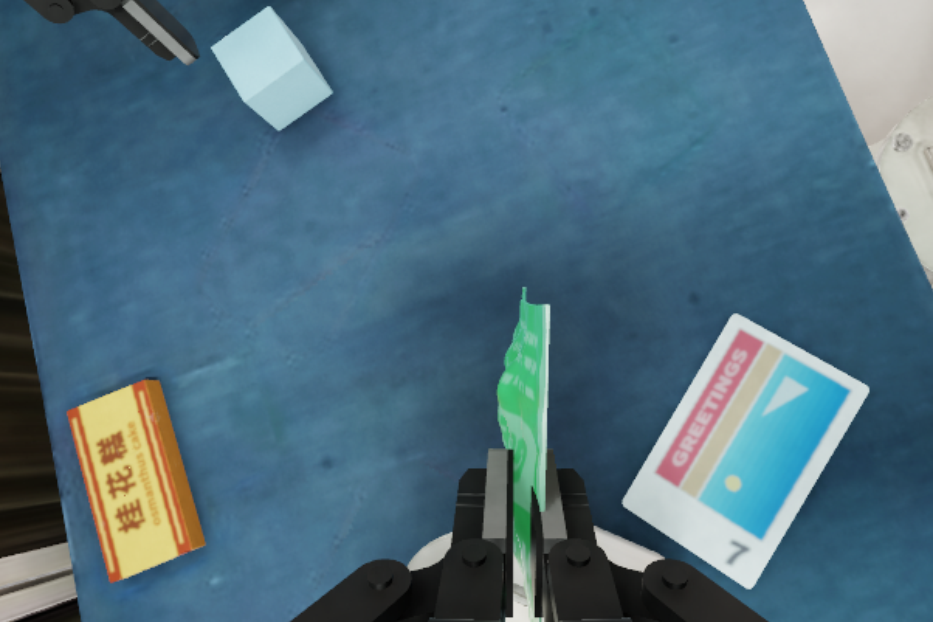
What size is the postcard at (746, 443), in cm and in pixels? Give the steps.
True span ≈ 14.2 cm
Edges: (685, 547), (802, 350)
Span in the image = √((802 − 685)² + (547 − 350)²) = 229 px
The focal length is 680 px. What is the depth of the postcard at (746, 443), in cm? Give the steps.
Distance = focal length × true span ÷ span in the image = 680 × 14.2 ÷ 229 = 42.2 cm
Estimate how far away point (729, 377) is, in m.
0.425
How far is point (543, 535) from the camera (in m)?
0.144
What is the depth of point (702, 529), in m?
0.415
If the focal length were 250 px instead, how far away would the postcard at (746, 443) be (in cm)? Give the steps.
Distance = focal length × true span ÷ span in the image = 250 × 14.2 ÷ 229 = 15.5 cm
